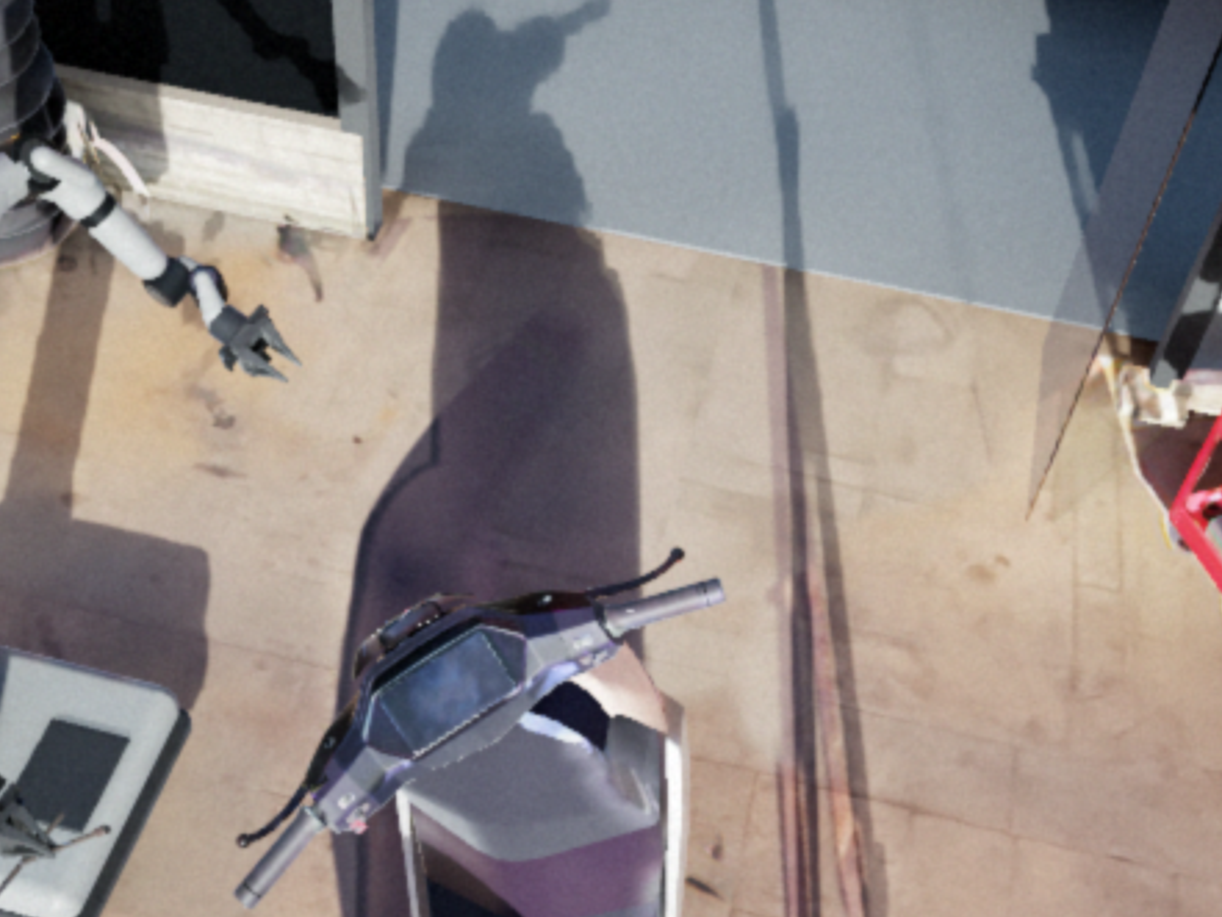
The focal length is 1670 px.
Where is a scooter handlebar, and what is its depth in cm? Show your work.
Pixel: (480, 652)
Endpoints: (410, 635), (483, 747)
Size in pixels = √((483 - 410)² + (747 - 635)²) = 134 px
Real size ≈ 17.7 cm
Depth = focal length × real size / size in pixels = 1670 × 17.7 / 134 = 220.6 cm
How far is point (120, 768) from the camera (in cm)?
293.0
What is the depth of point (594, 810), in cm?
231.5
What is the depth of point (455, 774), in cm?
227.7
